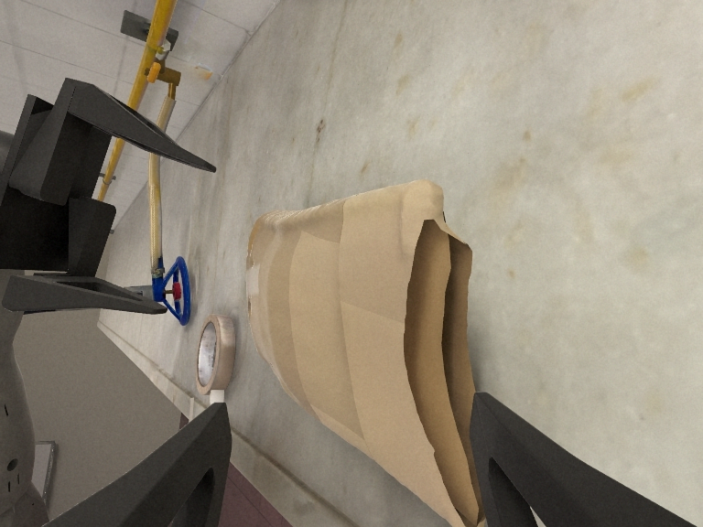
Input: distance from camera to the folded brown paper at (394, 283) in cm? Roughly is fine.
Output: 15 cm.
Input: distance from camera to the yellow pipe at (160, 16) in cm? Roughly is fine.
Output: 59 cm.
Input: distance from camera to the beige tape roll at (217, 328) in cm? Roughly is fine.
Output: 52 cm.
